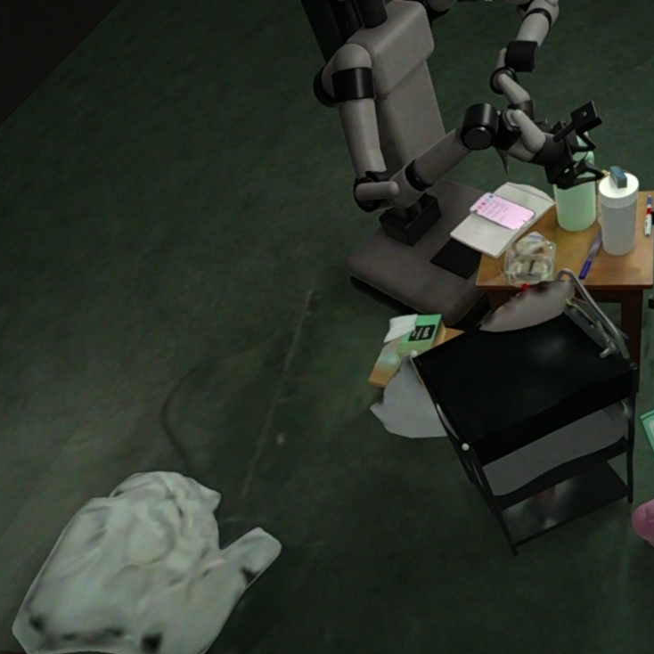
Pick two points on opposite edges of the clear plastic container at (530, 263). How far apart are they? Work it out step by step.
Actual size ≈ 11.1 cm
Edges: (504, 265), (555, 263)
Size in pixels = √((555 - 504)² + (265 - 263)²) = 51 px
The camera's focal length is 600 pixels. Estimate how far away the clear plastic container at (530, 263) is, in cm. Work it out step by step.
Distance from the camera = focal length · actual size / size in pixels = 600 · 11.1 / 51 = 130.6 cm
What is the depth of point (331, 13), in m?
1.401
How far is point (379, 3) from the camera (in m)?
1.332
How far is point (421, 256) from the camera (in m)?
1.920
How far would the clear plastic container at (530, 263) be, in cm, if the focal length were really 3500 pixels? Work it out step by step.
Distance from the camera = focal length · actual size / size in pixels = 3500 · 11.1 / 51 = 761.8 cm
